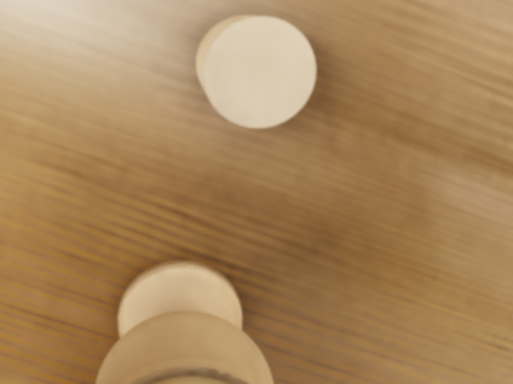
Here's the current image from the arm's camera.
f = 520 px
(1) More than 0.71 inches wide: is that true of the light wooden cylinder?
Solution: yes
(2) In this picture, how far from the camera is the light wooden cylinder, in inches? Round it.
Solution: 5
